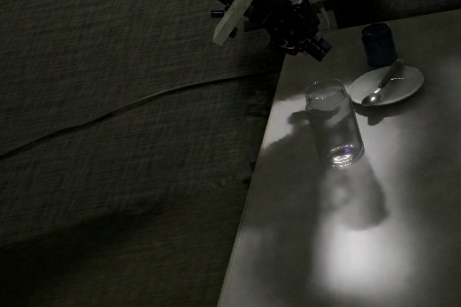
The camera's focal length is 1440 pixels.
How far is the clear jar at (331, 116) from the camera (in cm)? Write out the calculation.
Actual size ≈ 14.9 cm
Edge pixels: (322, 80), (344, 166)
Apparent size = √((344 - 322)² + (166 - 80)²) = 89 px
Depth = focal length · actual size / apparent size = 1440 · 14.9 / 89 = 241.1 cm
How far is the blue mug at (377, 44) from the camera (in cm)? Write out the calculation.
Actual size ≈ 5.8 cm
Edge pixels: (363, 48), (394, 41)
Apparent size = √((394 - 363)² + (48 - 41)²) = 32 px
Depth = focal length · actual size / apparent size = 1440 · 5.8 / 32 = 261.0 cm
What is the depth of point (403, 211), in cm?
227.4
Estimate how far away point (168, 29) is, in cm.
421.1
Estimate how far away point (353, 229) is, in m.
2.27
